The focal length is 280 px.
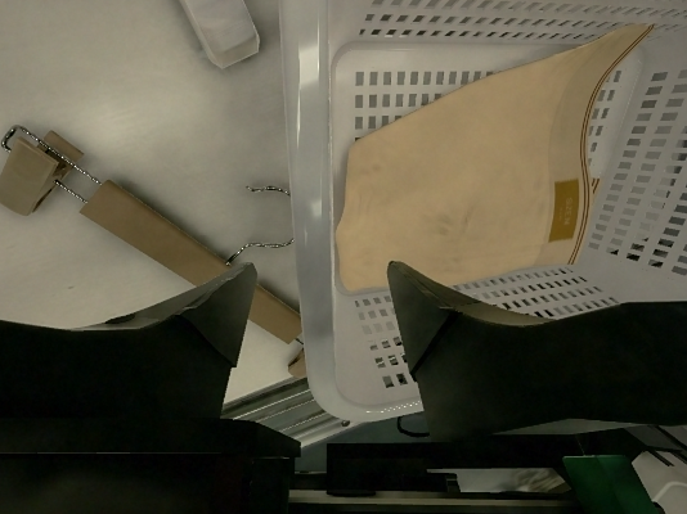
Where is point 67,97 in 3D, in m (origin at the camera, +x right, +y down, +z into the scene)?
(-0.168, -0.097, 0.150)

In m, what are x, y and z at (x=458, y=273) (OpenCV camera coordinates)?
(0.107, 0.014, 0.278)

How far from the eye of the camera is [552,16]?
0.177 meters

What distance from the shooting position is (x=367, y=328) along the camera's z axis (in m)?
0.304

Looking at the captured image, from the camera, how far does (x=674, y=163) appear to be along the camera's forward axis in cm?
25.4

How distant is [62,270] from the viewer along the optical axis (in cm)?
18.9

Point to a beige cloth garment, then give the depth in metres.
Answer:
(535,193), 0.265 metres

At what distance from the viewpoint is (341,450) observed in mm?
69

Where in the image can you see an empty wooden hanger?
(130,225)

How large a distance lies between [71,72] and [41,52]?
0.015 meters

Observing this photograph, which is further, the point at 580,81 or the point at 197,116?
the point at 580,81

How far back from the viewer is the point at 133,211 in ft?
0.568

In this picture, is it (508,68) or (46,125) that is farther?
(508,68)

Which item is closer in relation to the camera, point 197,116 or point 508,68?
point 197,116

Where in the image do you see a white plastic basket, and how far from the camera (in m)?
(324, 88), 0.099 m

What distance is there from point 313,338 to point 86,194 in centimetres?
18.2

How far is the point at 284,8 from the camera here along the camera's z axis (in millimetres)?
86

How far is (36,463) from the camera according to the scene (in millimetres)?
26

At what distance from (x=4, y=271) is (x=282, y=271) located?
0.641ft

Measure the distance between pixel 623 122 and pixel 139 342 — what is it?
394mm
